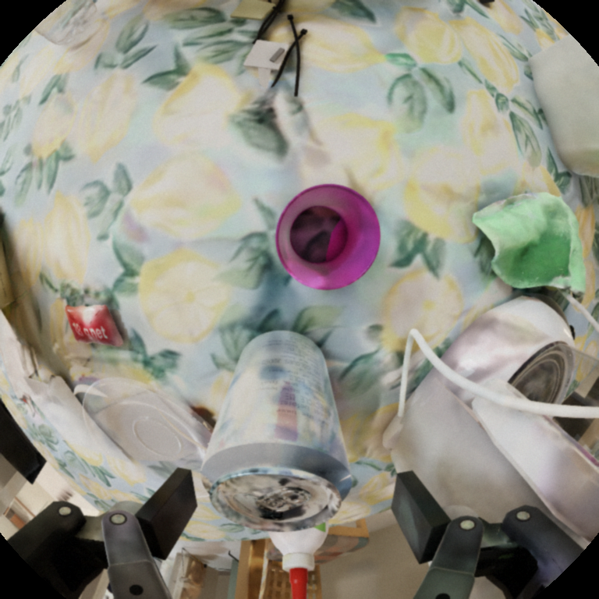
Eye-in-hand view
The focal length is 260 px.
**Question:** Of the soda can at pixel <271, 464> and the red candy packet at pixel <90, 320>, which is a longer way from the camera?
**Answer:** red candy packet

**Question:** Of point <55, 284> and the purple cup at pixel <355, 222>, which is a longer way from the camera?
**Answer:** point <55, 284>

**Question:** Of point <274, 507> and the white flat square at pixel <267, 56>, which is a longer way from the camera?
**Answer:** white flat square at pixel <267, 56>

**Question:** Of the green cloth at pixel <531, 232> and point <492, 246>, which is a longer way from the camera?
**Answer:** point <492, 246>

